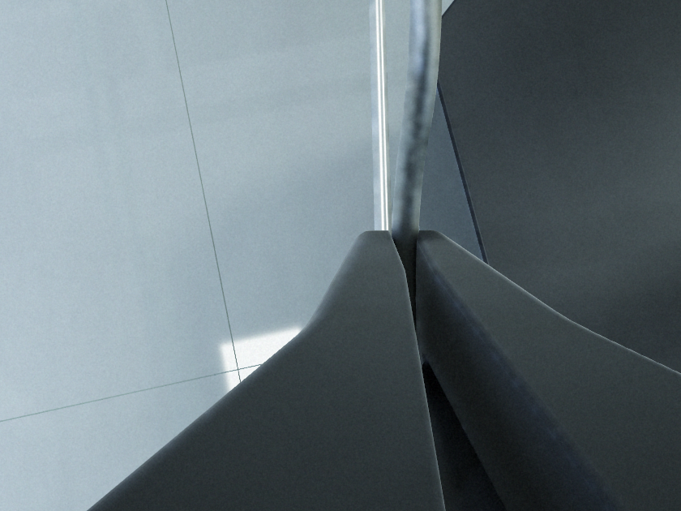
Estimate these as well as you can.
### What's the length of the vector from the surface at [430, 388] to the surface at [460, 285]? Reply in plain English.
Straight-line distance, the surface at [430, 388] to the surface at [460, 285]: 0.019 m.

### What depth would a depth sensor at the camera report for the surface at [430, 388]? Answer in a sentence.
Measured from the camera, the surface at [430, 388] is 0.091 m away.

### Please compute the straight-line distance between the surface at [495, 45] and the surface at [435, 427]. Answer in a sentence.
Between the surface at [495, 45] and the surface at [435, 427], the distance is 0.669 m.

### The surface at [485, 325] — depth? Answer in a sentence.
The z-distance from the camera to the surface at [485, 325] is 0.065 m.

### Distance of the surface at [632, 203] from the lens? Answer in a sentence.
The depth of the surface at [632, 203] is 0.676 m.

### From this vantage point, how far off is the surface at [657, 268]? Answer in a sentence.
The scene depth at the surface at [657, 268] is 0.658 m.

